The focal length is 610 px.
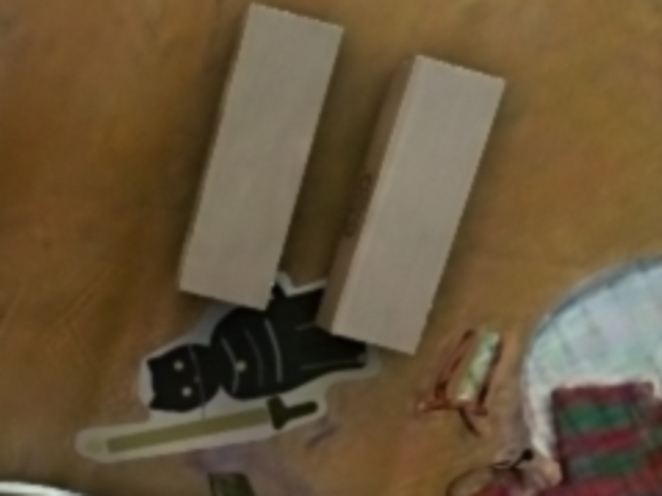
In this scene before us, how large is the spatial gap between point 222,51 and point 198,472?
123 mm

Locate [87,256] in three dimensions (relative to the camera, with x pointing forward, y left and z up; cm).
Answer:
(16.4, 7.1, -0.2)

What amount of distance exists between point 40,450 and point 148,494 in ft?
0.118

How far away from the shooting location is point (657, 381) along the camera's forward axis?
22.2 centimetres

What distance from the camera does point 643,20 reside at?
21.3 cm

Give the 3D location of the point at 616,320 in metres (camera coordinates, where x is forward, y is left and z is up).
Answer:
(0.216, -0.077, -0.023)

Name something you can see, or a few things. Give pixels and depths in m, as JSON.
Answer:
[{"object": "wooden block", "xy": [217, 261], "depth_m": 0.161}]

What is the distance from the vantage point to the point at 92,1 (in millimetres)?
162

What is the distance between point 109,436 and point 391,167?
0.110 metres

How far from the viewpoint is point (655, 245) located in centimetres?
21.9

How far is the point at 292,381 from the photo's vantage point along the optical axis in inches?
7.30

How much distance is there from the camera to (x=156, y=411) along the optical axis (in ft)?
0.565

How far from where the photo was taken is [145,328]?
6.70 inches

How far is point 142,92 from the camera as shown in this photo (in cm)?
16.7

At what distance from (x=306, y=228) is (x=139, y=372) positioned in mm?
64
